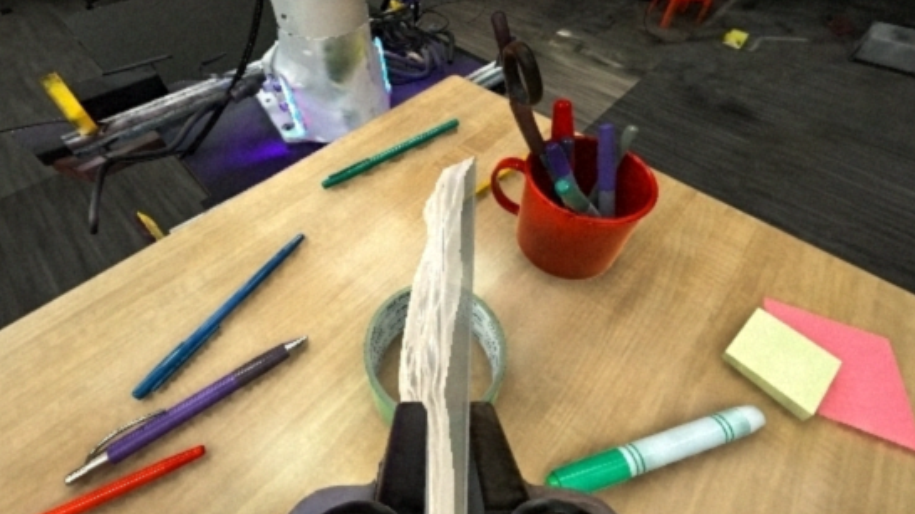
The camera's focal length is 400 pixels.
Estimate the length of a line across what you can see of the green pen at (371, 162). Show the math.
Actual size ≈ 16.6 cm
Edge pixels: (321, 187), (459, 120)
Size in the image = sqrt((459 - 321)^2 + (187 - 120)^2) = 153 px
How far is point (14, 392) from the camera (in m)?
0.257
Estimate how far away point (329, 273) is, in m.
0.317
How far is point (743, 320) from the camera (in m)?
0.288
